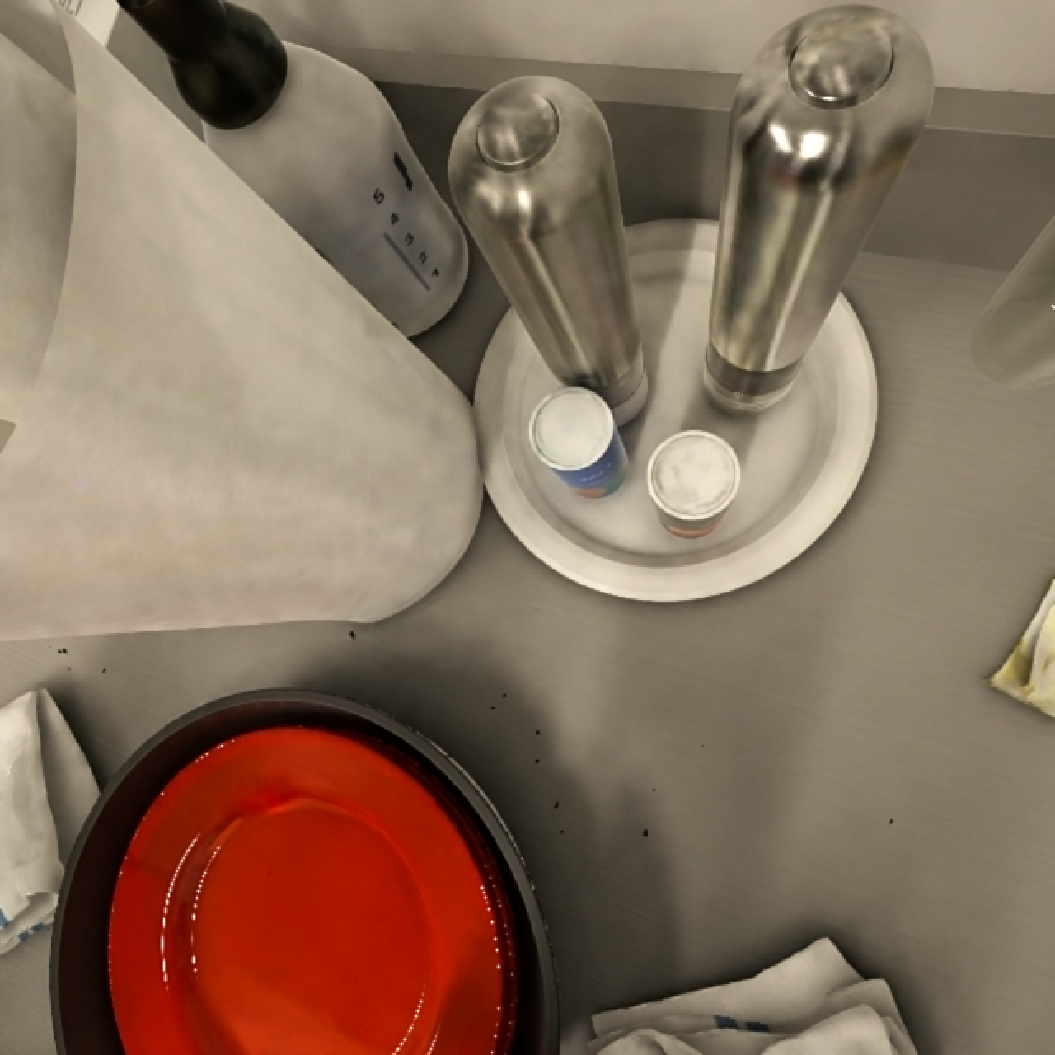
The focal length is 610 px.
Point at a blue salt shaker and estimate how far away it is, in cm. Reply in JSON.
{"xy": [581, 454], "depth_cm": 29.1}
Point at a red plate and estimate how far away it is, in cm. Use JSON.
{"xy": [503, 1044], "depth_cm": 32.4}
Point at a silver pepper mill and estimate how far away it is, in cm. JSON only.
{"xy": [843, 89], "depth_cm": 14.8}
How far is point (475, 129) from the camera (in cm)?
17.4
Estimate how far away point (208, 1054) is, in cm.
36.7
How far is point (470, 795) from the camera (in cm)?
31.8
